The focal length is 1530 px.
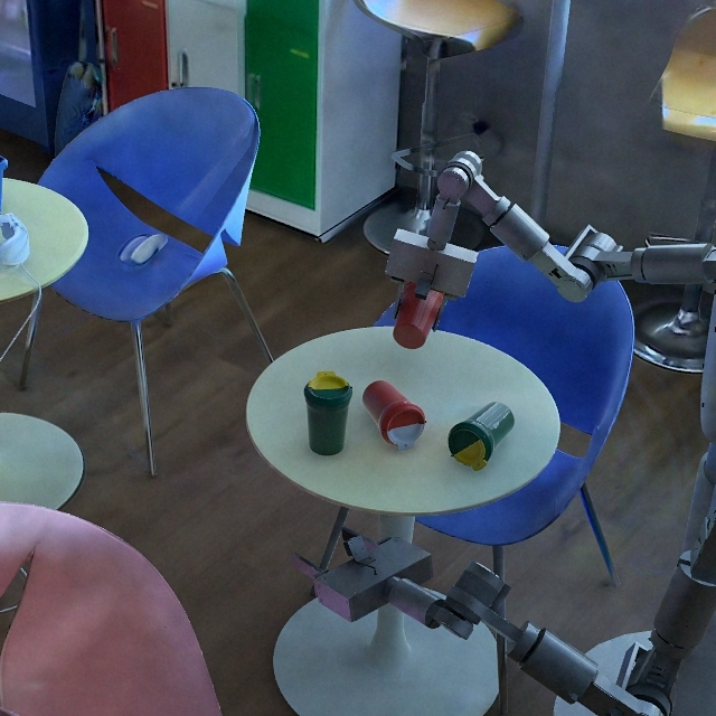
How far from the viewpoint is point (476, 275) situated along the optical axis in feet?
10.97

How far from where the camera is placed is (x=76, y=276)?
3855 millimetres

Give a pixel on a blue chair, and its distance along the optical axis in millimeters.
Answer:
(209,151), 3950 millimeters

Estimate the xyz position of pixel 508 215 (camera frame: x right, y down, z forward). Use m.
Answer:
(0.285, -0.270, 2.897)

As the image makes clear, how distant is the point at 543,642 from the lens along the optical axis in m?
2.20

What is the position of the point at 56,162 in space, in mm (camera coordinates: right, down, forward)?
(-776, -503, 3939)

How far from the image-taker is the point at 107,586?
9.250 feet

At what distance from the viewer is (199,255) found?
12.957 feet

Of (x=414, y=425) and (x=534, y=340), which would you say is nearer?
(x=414, y=425)

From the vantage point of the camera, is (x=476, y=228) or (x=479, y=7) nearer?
(x=479, y=7)

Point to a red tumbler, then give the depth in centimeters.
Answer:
[375,392], 288.4 centimeters

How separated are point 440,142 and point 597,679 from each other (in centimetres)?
273.8

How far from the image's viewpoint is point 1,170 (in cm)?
348.6

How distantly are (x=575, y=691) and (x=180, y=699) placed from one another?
0.81 metres

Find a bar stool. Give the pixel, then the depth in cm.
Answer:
(501,22), 443.3 cm

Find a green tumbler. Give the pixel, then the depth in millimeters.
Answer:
(329, 420), 2768 millimeters

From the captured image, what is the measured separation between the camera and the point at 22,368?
4.10 m

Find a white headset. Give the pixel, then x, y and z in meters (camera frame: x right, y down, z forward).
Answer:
(19, 245), at (-0.729, -0.242, 3.297)

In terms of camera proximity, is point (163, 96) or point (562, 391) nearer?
point (562, 391)

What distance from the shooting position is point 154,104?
3.96m

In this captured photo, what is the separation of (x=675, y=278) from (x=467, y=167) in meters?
0.44

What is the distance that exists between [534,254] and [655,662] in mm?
940
